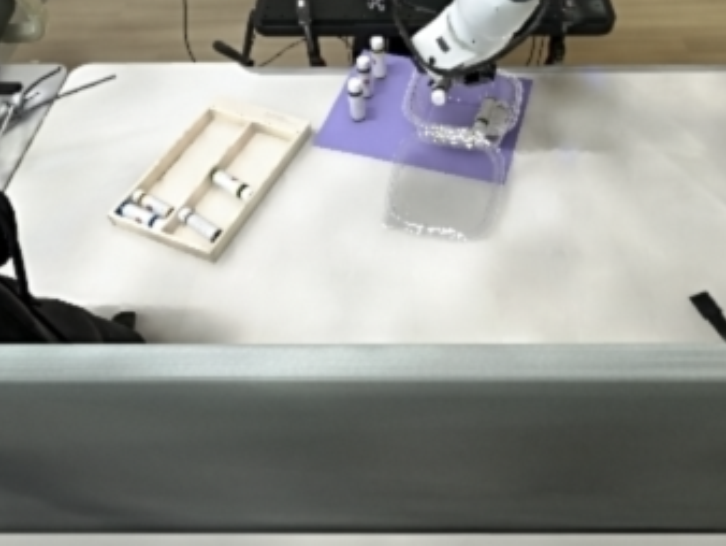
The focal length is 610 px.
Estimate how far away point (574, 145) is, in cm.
101.3
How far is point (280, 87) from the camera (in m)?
1.108
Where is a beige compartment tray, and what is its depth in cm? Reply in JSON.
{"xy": [187, 168], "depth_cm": 98.6}
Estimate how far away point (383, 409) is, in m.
0.380
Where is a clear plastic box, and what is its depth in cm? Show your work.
Location: (422, 188)
Edge pixels: (402, 139), (504, 161)
Size in pixels = √((504 - 402)² + (161 - 139)²) = 104 px
Actual size ≈ 16.3 cm
Depth = focal length × actual size / size in pixels = 610 × 16.3 / 104 = 95.6 cm
